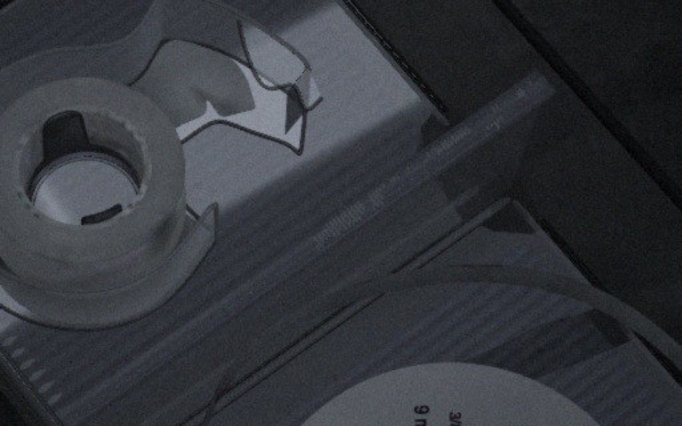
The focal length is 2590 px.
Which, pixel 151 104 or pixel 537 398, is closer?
pixel 537 398

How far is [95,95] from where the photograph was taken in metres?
0.552

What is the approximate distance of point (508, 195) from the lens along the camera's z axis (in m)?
0.570

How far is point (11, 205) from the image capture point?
0.541 m

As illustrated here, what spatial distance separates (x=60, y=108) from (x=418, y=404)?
0.105m

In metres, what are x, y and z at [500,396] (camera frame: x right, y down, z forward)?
(0.031, 0.036, 0.510)

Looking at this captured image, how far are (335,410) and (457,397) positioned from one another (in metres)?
0.024

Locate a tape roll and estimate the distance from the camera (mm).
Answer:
(164, 71), 577 mm

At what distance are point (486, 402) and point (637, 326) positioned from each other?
54 mm

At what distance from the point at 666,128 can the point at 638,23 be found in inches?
1.04

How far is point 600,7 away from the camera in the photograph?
23.45 inches

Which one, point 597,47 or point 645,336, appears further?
point 597,47

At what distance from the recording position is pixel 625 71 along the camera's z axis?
0.581 meters

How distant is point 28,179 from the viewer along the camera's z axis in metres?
0.560

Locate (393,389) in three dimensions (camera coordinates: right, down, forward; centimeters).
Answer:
(1.0, 3.5, 50.9)

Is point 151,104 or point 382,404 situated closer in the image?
point 382,404

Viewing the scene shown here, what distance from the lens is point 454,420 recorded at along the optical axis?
1.668 ft

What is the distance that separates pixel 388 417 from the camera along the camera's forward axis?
50.8 cm
